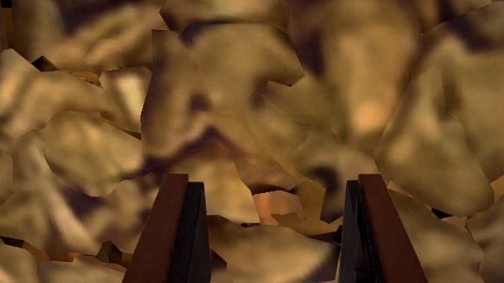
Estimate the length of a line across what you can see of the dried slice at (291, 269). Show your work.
Actual span: about 2.5 cm
Edges: (220, 257), (335, 277)
Span in pixels = sqrt((335 - 220)^2 + (277 - 257)^2) = 117 px
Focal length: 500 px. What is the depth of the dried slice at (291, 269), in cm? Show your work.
Depth = focal length * actual span / span in pixels = 500 * 2.5 / 117 = 10.7 cm
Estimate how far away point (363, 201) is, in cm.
8.6
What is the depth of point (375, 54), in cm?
9.9
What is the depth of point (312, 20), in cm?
9.6
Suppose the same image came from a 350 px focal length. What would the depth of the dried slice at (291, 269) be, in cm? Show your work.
Depth = focal length * actual span / span in pixels = 350 * 2.5 / 117 = 7.5 cm
